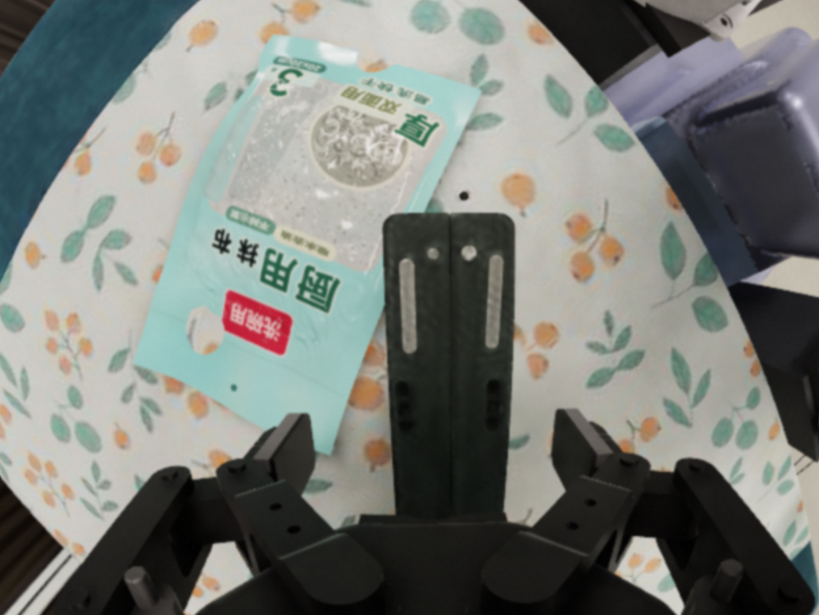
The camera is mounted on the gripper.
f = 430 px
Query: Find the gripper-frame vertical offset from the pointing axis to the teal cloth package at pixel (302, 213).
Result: 8.7 centimetres up
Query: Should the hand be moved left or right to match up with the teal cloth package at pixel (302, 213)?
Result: left
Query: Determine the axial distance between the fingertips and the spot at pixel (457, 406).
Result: approximately 5.7 centimetres
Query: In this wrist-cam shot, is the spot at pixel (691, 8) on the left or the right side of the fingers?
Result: right
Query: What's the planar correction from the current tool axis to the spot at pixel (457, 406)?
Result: 1.2 centimetres right and 1.4 centimetres down
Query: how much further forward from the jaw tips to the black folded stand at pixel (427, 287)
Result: approximately 5.6 centimetres
